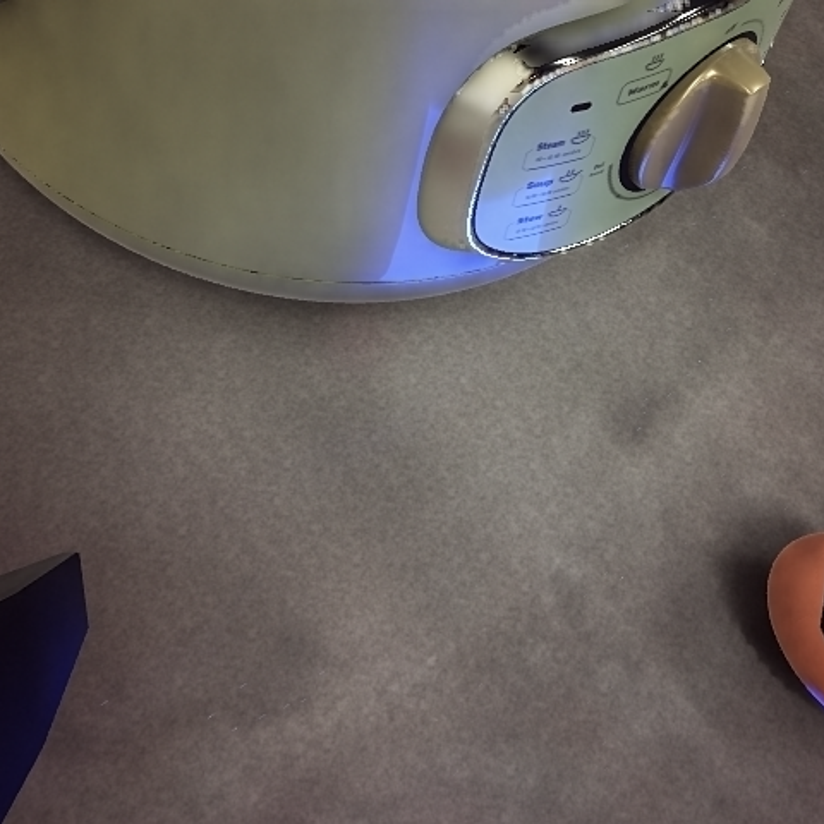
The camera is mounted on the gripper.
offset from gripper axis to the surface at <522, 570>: Right: 2 centimeters and down: 6 centimeters.
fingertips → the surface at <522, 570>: 14 centimeters.
